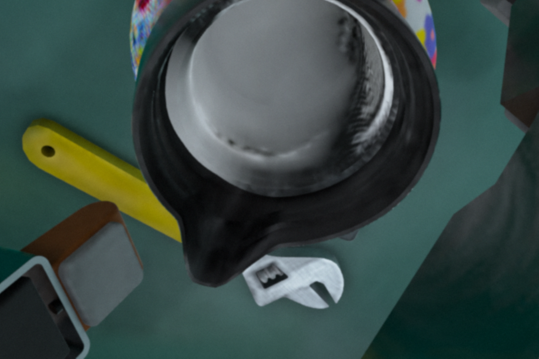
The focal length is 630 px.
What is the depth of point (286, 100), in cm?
26.7
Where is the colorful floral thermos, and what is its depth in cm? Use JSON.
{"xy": [253, 225], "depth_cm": 21.7}
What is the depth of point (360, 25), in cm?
24.4
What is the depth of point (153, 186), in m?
0.19
